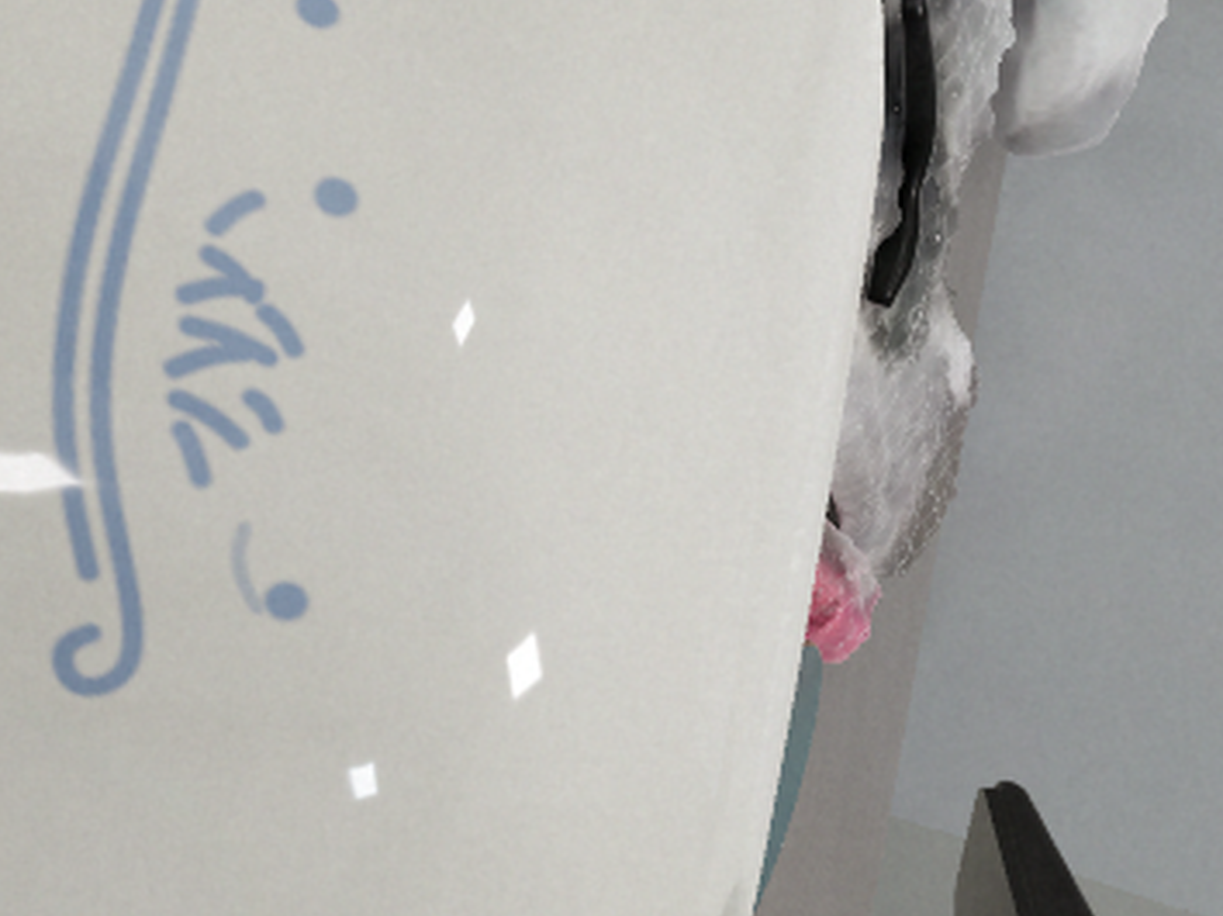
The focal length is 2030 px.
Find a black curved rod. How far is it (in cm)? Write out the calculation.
Position in the image: (896, 250)
Edge pixels: (890, 307), (926, 6)
Size in the image = sqrt((926 - 890)**2 + (307 - 6)**2) = 303 px
Physical size ~ 5.8 cm
Depth = focal length * physical size / size in the image = 2030 * 5.8 / 303 = 38.9 cm
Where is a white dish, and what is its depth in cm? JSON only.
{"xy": [430, 506], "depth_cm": 10.2}
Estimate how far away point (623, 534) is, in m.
0.107
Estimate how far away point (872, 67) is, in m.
0.136
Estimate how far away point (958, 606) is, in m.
0.870
